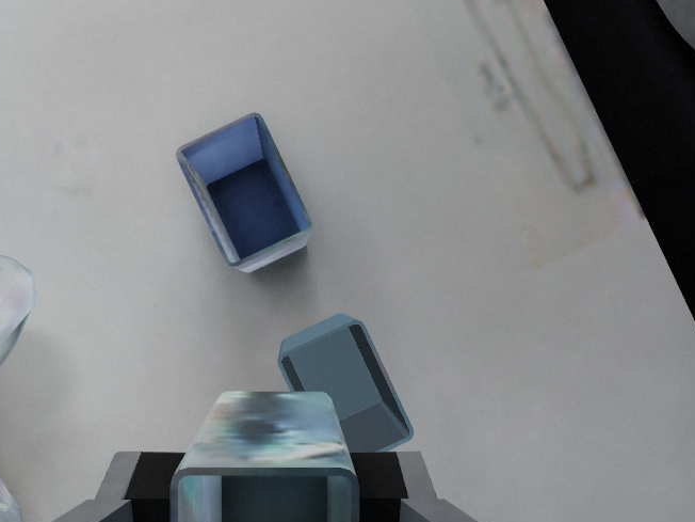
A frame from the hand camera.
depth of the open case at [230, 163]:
26 cm
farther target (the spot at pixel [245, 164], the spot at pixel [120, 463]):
The spot at pixel [245, 164]
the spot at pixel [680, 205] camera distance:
98 cm
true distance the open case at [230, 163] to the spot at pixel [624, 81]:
19 cm
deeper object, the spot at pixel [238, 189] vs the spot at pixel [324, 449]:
The spot at pixel [238, 189]
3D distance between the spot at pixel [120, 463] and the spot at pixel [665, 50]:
28 cm
